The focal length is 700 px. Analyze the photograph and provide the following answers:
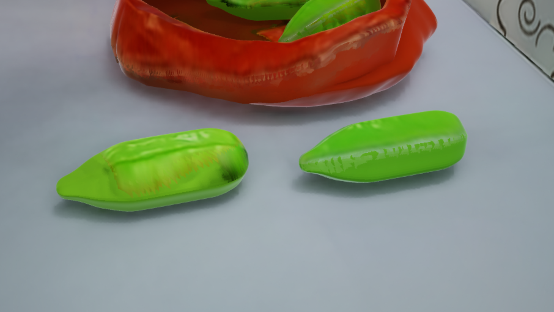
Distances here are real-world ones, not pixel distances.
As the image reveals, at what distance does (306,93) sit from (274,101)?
0.025m

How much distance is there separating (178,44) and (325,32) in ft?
0.367

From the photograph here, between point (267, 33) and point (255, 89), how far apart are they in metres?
0.153

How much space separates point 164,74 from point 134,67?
0.029m

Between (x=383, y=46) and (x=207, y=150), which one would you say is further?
(x=383, y=46)

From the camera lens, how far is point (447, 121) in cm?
49.8

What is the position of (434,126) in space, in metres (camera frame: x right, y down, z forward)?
(0.110, -0.020, 0.493)

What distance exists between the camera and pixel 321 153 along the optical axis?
0.480 m

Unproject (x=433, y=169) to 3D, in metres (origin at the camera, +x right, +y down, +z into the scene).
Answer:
(0.111, 0.009, 0.498)

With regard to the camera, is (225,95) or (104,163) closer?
(104,163)

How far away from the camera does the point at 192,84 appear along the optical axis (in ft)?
1.768

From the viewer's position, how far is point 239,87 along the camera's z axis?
1.723 feet

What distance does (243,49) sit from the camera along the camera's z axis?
51.7 cm

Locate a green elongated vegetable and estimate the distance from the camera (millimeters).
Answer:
(350, 144), 478 millimeters

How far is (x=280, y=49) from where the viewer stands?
0.514 m

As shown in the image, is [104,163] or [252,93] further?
[252,93]

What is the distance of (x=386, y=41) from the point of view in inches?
21.38

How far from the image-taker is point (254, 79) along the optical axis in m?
0.519
